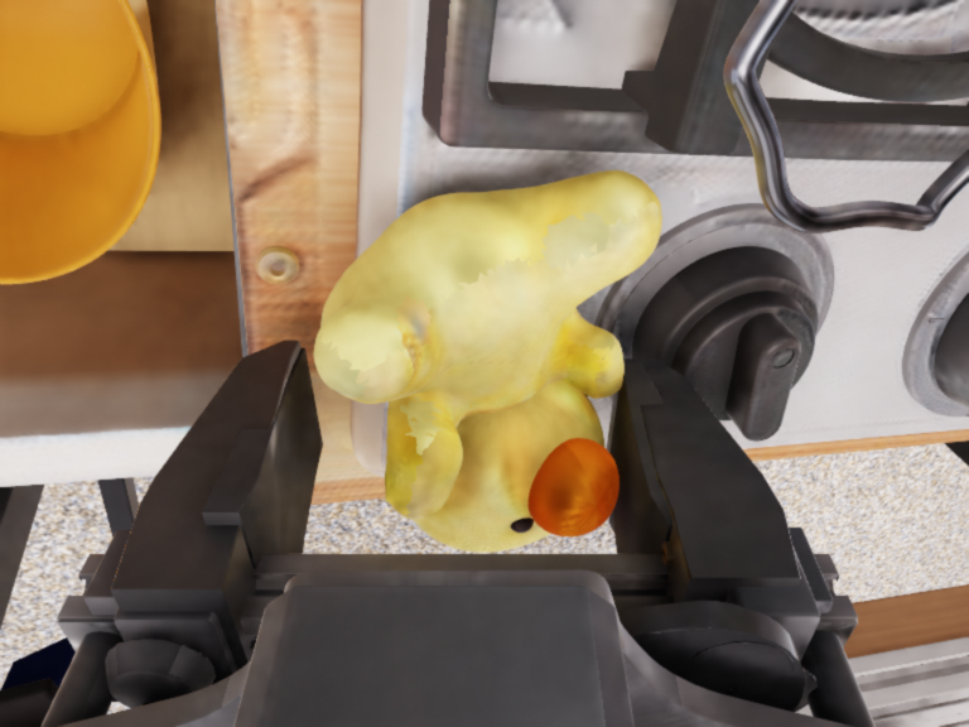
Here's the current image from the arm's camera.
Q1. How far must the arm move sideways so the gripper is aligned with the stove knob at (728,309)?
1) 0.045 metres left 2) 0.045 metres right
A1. 2

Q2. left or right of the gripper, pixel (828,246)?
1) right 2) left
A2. 1

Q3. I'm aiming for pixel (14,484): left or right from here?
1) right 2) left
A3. 2

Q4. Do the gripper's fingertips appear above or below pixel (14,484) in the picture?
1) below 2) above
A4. 2

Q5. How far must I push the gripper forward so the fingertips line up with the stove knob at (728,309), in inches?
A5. 0.3 inches

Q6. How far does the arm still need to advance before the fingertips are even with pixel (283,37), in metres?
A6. 0.016 metres

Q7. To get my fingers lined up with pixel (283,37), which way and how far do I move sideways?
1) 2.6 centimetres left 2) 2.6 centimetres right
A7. 1

